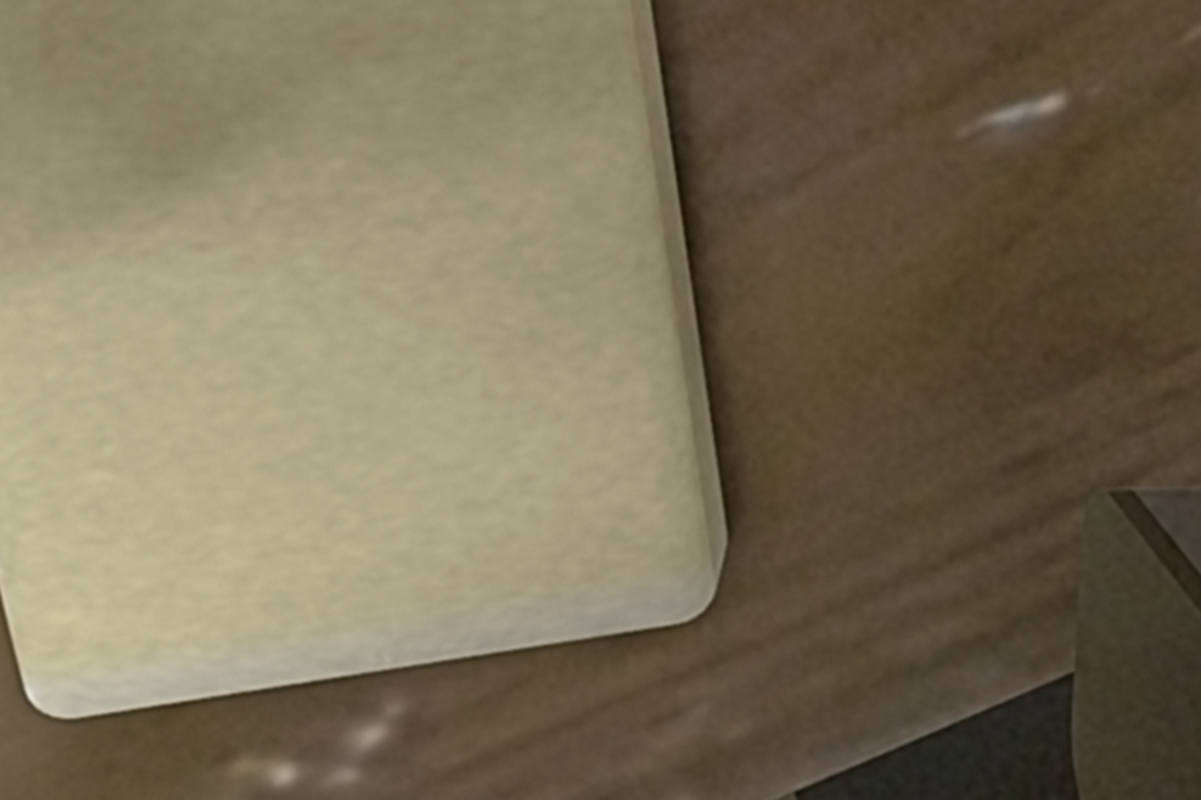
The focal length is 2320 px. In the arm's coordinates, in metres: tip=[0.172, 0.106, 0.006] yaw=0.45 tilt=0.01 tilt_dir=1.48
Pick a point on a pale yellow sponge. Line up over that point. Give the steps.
Pale yellow sponge: pixel (392, 95)
Going straight down, the gripper lands at: (401, 280)
Error right in the image ≈ -0.001 m
Error up in the image ≈ 0.019 m
Image right, in the arm's axes = (cos(yaw), sin(yaw)) = (cos(0.45), sin(0.45)) = (0.900, 0.435)
Image up, in the arm's axes = (-sin(yaw), cos(yaw)) = (-0.435, 0.900)
Move = error right × image right + error up × image up = -0.001 × (0.900, 0.435) + 0.019 × (-0.435, 0.900) = (-0.009, 0.017) m
Target = tip + move = (0.172, 0.106) + (-0.009, 0.017) = (0.163, 0.123) m
Length of the move = √((-0.009)² + 0.017²) = 0.019 m
Lined up already (within 0.02 m)? 0.019 < 0.02, so yes
